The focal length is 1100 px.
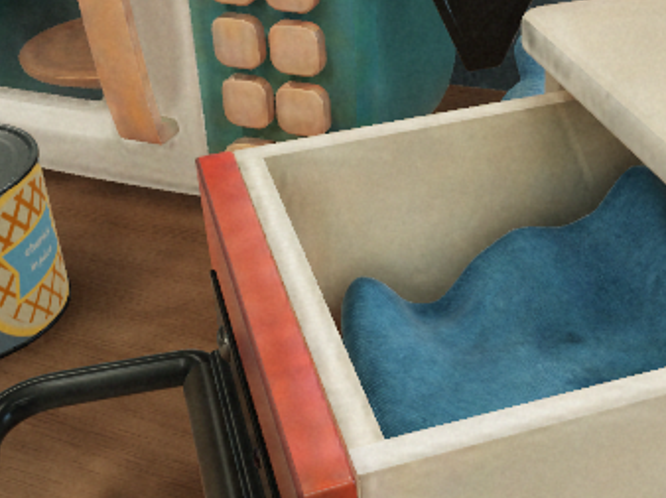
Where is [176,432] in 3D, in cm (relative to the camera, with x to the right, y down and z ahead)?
(-4.1, 4.9, 30.2)

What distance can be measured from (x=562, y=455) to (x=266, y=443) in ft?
0.18

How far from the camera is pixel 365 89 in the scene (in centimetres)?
35.4

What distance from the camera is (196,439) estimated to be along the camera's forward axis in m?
0.24

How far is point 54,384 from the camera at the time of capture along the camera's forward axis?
0.26m

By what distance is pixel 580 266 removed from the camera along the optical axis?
0.26 metres

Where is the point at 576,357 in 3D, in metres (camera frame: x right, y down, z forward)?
(0.054, 0.024, 0.240)

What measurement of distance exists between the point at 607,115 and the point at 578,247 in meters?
0.05

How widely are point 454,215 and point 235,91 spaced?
0.12 metres

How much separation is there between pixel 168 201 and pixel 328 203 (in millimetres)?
163

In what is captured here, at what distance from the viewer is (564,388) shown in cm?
23.1

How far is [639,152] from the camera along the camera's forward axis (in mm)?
218

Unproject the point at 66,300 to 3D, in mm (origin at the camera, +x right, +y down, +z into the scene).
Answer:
(-84, 16, 358)

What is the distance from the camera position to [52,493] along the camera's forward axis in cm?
28.7

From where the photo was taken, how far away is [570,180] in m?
0.28

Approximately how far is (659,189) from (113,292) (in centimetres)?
18.2

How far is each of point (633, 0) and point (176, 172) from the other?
0.19 metres

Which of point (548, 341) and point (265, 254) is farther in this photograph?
point (548, 341)

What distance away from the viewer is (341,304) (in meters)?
0.28
